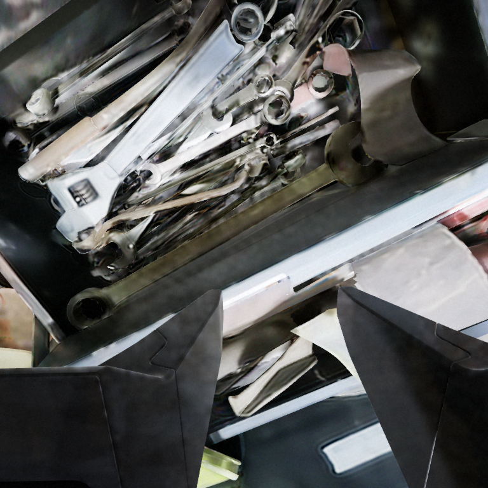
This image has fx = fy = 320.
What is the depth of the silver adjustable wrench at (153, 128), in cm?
26.3
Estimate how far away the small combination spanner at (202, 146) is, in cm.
26.1
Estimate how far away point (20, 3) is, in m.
0.166
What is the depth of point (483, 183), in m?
0.156
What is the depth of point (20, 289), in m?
0.237
